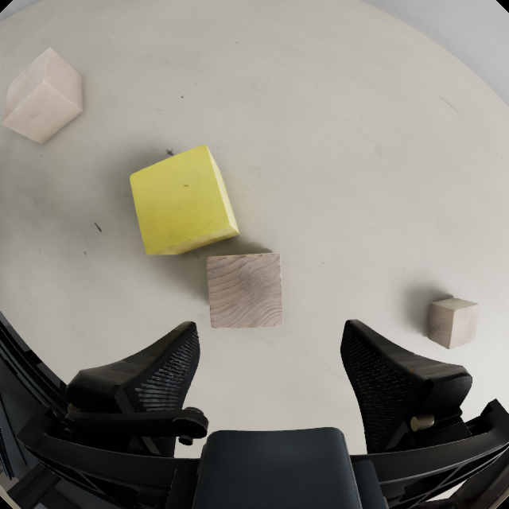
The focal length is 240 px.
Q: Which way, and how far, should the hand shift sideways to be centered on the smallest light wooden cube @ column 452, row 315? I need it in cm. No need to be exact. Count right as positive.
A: 17
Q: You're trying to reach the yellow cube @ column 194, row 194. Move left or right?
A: left
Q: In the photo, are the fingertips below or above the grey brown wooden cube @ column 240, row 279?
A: below
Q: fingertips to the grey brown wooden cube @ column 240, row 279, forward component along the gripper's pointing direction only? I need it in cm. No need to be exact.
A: 4
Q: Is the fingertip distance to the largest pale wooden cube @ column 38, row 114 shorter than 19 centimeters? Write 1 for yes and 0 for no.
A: 0
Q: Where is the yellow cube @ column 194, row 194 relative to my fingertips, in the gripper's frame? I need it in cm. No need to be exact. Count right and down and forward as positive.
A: -5, -7, 5
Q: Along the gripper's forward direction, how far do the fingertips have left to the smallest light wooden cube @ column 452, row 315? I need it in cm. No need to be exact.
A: 4
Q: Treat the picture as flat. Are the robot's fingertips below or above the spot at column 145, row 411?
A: above
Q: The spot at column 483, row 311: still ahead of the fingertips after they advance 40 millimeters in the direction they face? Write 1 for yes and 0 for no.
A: 1
